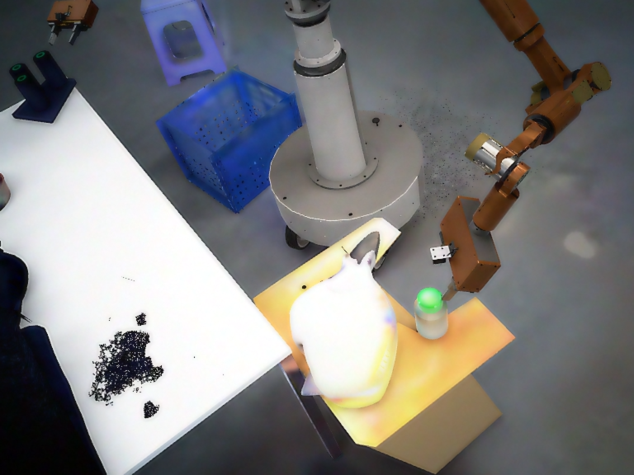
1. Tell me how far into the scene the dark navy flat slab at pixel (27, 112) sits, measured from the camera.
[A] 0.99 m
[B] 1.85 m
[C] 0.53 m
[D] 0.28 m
B
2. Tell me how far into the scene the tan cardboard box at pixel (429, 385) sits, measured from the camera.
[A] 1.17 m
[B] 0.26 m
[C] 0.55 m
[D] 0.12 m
A
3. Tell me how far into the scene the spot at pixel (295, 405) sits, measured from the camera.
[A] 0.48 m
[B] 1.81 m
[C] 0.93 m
B
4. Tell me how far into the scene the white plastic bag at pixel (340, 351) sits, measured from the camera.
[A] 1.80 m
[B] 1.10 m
B
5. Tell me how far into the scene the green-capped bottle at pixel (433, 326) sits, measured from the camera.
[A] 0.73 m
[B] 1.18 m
B
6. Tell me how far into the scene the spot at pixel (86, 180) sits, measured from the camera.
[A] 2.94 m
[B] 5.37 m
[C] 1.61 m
C
